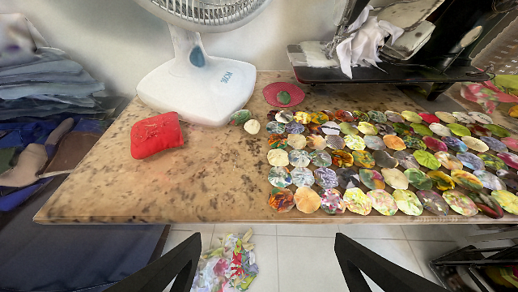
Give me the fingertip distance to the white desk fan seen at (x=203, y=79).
about 32.7 centimetres
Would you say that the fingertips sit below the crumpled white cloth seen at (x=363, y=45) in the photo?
yes
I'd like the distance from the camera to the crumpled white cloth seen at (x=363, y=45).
about 30.0 centimetres
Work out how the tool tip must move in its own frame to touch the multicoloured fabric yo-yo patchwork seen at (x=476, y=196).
right by 29.7 centimetres; down by 3.2 centimetres; forward by 10.8 centimetres
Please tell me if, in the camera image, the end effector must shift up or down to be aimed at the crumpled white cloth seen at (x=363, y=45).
up
